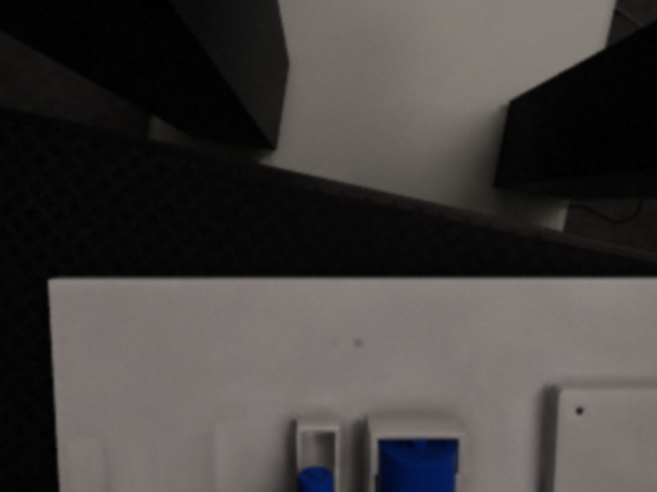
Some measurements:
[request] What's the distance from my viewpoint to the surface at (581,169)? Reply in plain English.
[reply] The range from the camera to the surface at (581,169) is 53.0 cm.
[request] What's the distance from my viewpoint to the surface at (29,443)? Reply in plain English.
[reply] The range from the camera to the surface at (29,443) is 22.2 cm.
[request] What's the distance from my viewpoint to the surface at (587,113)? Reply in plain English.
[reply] The range from the camera to the surface at (587,113) is 53.8 cm.
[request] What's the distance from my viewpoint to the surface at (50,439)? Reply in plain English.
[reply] The range from the camera to the surface at (50,439) is 22.2 cm.
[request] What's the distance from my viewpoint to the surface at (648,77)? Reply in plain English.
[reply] The range from the camera to the surface at (648,77) is 44.3 cm.
